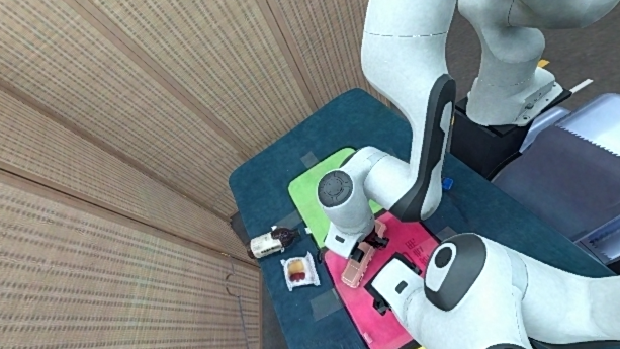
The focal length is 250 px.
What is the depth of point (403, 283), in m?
0.40
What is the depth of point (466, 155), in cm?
89.4
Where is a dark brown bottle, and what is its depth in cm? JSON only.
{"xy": [257, 246], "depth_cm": 81.2}
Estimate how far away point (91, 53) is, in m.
0.96
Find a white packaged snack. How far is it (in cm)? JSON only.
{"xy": [301, 273], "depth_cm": 73.8}
